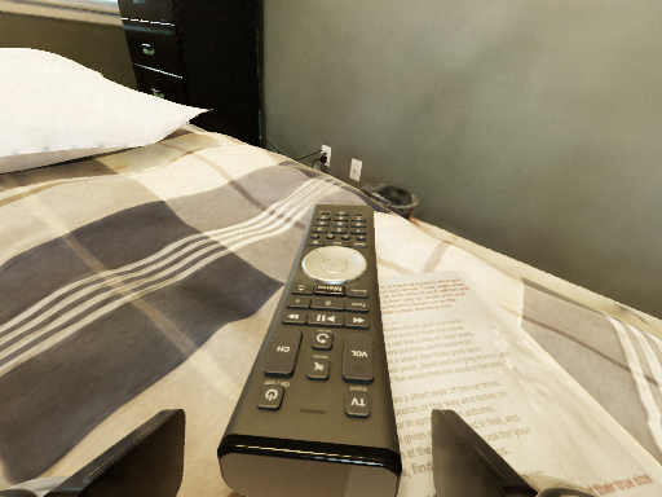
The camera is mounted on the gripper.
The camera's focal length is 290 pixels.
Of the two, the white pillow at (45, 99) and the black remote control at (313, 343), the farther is the white pillow.
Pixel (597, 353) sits 179 mm from the camera.
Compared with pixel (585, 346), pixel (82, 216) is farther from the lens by 60 mm.
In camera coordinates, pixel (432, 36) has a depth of 1191 mm.
